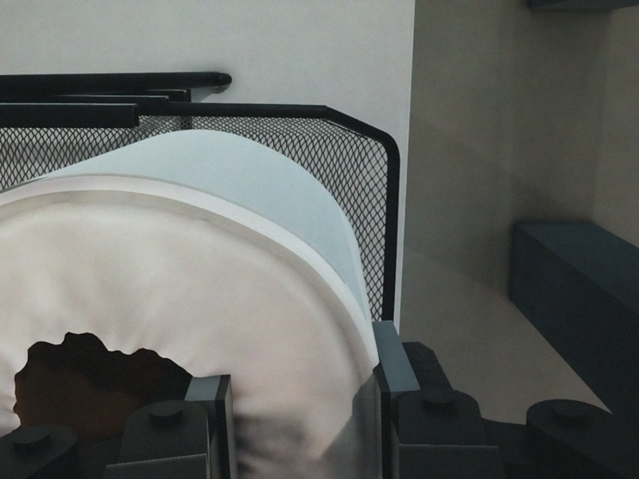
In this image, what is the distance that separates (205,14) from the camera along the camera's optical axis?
18.70 inches

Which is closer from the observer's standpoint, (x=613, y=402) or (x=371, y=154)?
(x=371, y=154)

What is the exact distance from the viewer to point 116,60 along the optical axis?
1.574ft

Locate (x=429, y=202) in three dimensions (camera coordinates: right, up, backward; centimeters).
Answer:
(19.1, 6.5, -128.6)

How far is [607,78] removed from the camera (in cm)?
124.6

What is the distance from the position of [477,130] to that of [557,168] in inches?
6.20

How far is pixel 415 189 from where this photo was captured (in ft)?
4.200

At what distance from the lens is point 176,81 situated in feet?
1.423

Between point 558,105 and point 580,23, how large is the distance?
0.135 meters

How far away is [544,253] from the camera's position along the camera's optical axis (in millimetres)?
1139

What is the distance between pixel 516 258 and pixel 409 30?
86.8cm

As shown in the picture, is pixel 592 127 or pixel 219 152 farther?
pixel 592 127

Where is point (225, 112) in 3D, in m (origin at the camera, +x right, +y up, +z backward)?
(-0.044, 0.060, -0.347)

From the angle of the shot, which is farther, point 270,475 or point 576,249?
point 576,249

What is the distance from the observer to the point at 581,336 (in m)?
0.996

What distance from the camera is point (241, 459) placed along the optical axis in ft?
0.435

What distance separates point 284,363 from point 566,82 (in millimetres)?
1228
